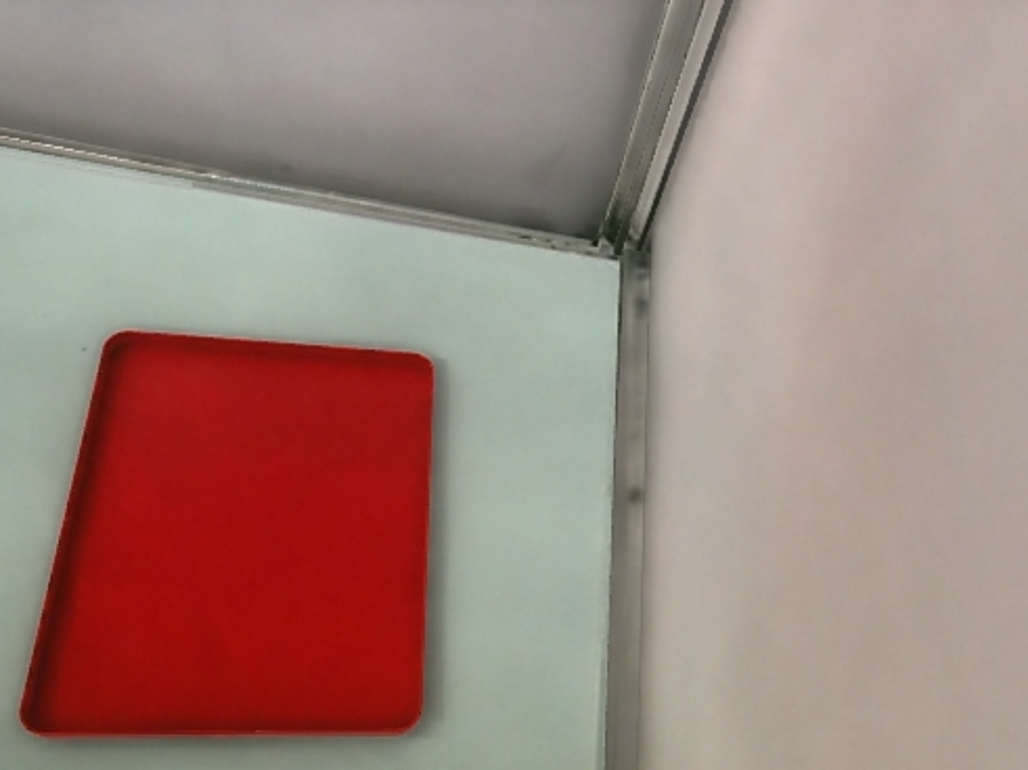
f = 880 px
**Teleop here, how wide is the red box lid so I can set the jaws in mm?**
204 millimeters

